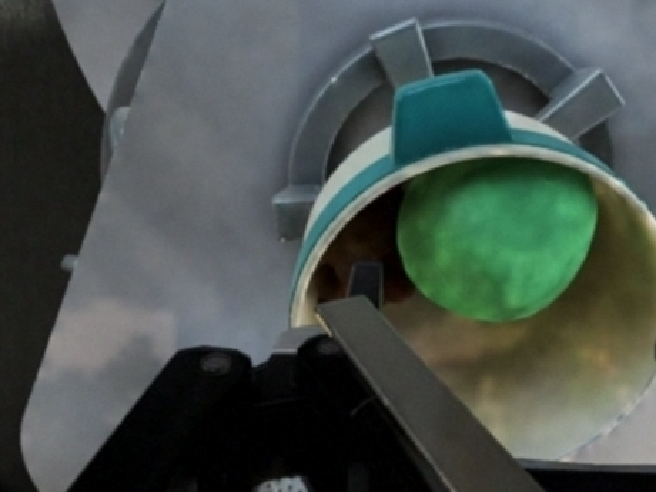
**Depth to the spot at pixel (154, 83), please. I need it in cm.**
Its depth is about 27.2 centimeters.

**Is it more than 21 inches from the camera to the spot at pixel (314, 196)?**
No.

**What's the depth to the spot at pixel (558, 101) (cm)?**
Approximately 25.2 centimeters.

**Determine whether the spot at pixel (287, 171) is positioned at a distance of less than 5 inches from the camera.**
No.

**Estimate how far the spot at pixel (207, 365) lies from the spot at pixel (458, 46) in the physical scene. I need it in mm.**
About 179 millimeters, straight-line.

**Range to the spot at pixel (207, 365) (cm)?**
It's roughly 11.5 centimeters from the lens.

